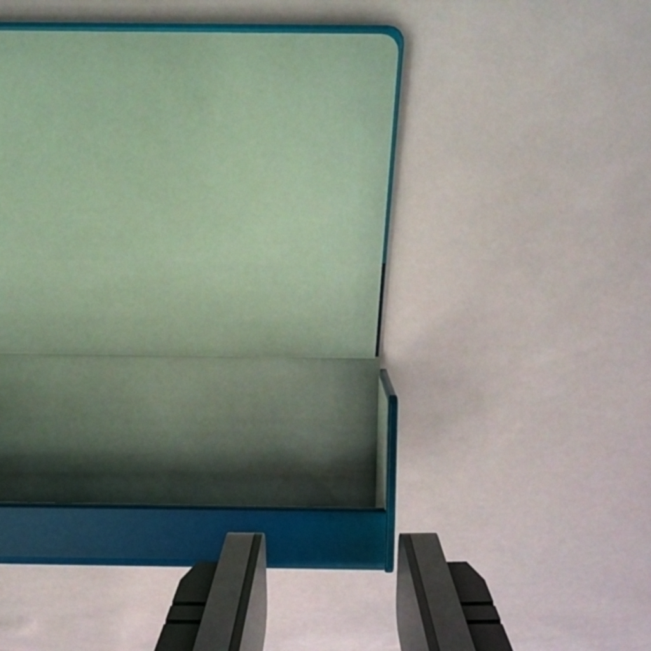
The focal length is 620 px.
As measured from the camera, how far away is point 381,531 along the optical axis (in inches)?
6.13

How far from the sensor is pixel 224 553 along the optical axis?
10.9 centimetres

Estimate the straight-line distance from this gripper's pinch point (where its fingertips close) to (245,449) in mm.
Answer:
76

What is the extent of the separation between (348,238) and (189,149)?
4.3cm

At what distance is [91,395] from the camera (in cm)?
18.2

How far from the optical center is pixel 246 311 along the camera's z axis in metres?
0.17

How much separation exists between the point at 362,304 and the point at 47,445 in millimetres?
103

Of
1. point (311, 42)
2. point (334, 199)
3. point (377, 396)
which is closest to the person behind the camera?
point (311, 42)

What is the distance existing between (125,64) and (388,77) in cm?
5.4

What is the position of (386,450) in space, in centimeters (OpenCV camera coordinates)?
(1.5, 3.1, 15.5)

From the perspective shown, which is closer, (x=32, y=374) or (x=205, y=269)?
(x=205, y=269)

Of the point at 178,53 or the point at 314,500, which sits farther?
the point at 314,500

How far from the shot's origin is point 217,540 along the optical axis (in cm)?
15.6

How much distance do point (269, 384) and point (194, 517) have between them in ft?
0.14

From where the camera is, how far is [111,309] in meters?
0.17

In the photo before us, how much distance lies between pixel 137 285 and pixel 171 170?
0.119 feet

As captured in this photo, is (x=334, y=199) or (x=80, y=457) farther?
(x=80, y=457)

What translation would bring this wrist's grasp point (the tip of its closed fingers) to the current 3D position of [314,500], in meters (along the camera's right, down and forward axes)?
(-0.005, 0.003, 0.073)

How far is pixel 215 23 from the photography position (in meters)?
0.12

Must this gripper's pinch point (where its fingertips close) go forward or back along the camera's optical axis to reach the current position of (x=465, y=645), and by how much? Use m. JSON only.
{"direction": "back", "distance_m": 0.025}

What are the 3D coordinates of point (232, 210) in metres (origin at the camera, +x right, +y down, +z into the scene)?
(-0.022, -0.028, 0.149)

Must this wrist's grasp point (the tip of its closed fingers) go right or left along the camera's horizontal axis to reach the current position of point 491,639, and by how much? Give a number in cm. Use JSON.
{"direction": "right", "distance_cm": 2.4}

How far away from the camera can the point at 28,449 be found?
185 millimetres

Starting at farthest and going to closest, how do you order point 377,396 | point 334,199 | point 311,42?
point 377,396 > point 334,199 > point 311,42

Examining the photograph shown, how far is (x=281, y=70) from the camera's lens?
0.419 feet

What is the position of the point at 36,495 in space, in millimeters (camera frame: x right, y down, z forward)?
(-87, 51, 187)
